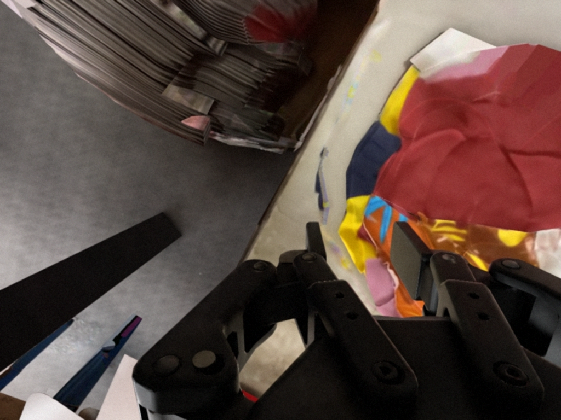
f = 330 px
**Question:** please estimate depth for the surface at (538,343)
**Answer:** 11.0 cm.

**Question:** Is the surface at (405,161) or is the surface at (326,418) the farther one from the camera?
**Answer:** The surface at (405,161).

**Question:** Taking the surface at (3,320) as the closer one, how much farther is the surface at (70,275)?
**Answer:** 16.7 cm.

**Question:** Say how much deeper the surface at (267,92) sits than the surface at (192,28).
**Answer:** 8.0 cm.

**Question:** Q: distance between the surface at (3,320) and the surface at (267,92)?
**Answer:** 57.1 cm.

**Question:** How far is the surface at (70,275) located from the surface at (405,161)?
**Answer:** 74.9 cm.

